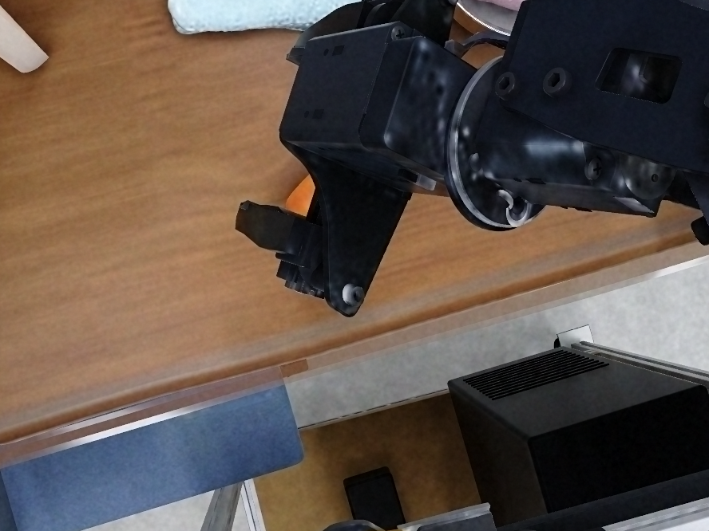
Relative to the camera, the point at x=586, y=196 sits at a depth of 137 mm.
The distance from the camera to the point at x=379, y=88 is 143 mm.
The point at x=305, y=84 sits 167 mm from the camera.
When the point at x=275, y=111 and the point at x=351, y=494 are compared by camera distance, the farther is the point at x=351, y=494.
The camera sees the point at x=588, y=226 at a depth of 342 mm.
